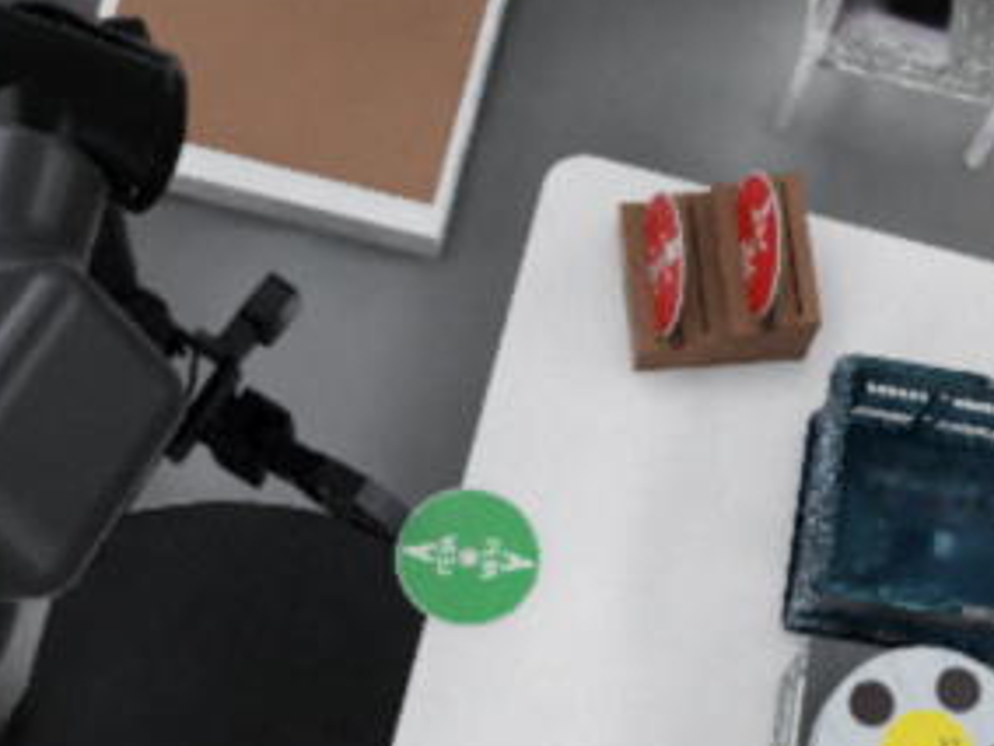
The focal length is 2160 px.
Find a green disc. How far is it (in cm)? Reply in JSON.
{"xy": [428, 548], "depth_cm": 180.4}
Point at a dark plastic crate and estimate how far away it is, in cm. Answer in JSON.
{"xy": [911, 499], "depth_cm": 187.7}
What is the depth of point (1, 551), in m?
1.017
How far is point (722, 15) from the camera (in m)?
2.792
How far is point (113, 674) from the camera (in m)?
2.166
